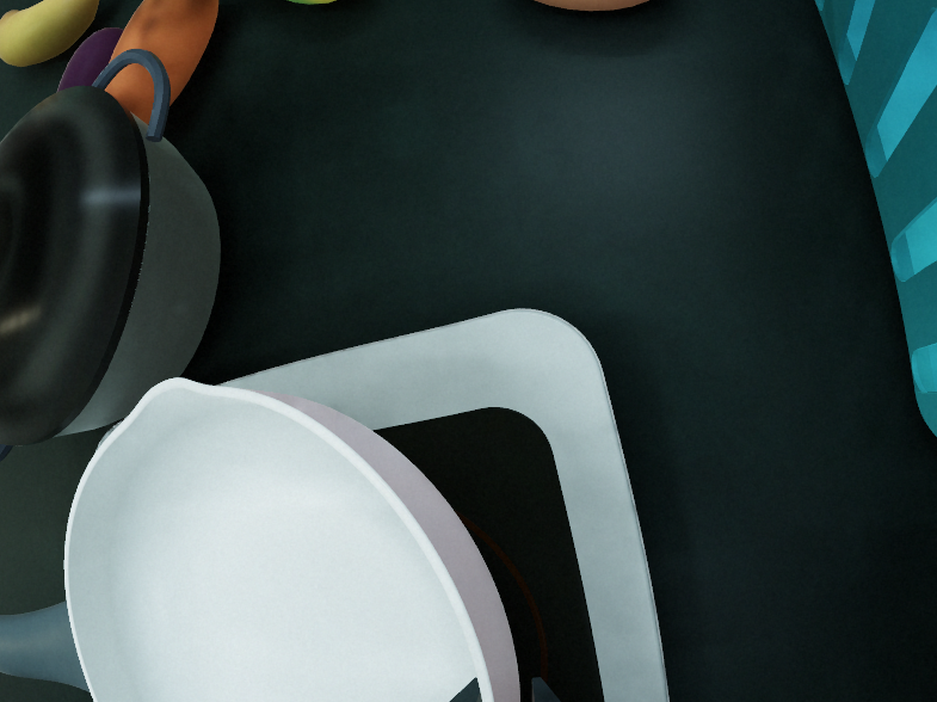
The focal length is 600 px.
(1) Need to align with the cookware at pixel (66, 188): what's my horizontal and vertical correction?
Solution: Left by 4.8 inches, up by 3.4 inches
(2) Which direction along each gripper axis, and how far, to get the fingertips on the grey pot at pixel (158, 330)?
Solution: Left by 4.1 inches, up by 1.5 inches, forward by 3.2 inches
(3) Along the approach axis, how far is the yellow banana ahead of the jaws?
Solution: 7.2 inches
(4) If I want the fingers aimed exactly at the yellow banana, how do I shift them without going forward?
Solution: Left by 9.1 inches, up by 6.7 inches
(5) Along the approach direction, how far must the gripper still advance to reach the cookware at pixel (66, 188)?
Solution: 3.0 inches
